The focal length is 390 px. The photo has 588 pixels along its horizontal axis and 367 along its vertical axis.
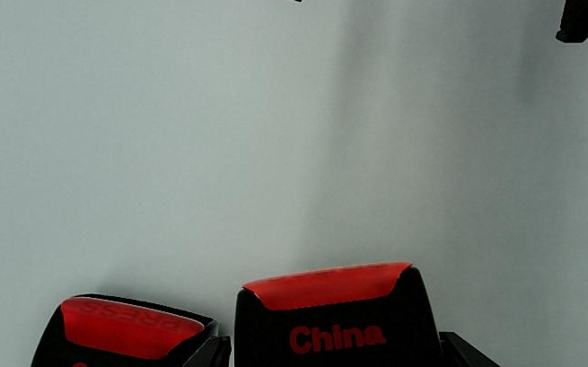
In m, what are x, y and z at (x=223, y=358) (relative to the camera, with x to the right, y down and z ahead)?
(-0.016, 0.040, 0.090)

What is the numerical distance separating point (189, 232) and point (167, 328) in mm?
42

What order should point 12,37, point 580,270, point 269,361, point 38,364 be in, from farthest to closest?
1. point 12,37
2. point 580,270
3. point 38,364
4. point 269,361

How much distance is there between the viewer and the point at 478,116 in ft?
0.549

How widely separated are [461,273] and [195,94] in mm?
133

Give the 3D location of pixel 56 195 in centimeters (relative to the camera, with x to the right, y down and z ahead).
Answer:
(-9.5, 0.5, 16.0)

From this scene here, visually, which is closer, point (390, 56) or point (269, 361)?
point (269, 361)

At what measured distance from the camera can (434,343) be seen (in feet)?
0.279

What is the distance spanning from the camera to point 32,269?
0.154m

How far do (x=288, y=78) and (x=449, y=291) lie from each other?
11.1cm

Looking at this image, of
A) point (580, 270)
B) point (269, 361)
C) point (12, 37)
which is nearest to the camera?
point (269, 361)

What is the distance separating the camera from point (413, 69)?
172mm

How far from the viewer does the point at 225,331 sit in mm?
149

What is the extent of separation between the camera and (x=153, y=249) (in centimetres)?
15.6

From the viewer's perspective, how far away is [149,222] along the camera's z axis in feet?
0.518

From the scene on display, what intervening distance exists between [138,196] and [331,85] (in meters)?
0.093

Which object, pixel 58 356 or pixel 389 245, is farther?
pixel 389 245

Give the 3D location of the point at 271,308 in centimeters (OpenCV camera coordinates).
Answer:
(-0.5, 3.0, 9.4)

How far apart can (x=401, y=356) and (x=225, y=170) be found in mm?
103

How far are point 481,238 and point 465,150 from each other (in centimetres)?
3.8

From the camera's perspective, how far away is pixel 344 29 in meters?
0.176

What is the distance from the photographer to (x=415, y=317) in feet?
0.285

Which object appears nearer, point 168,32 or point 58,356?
point 58,356
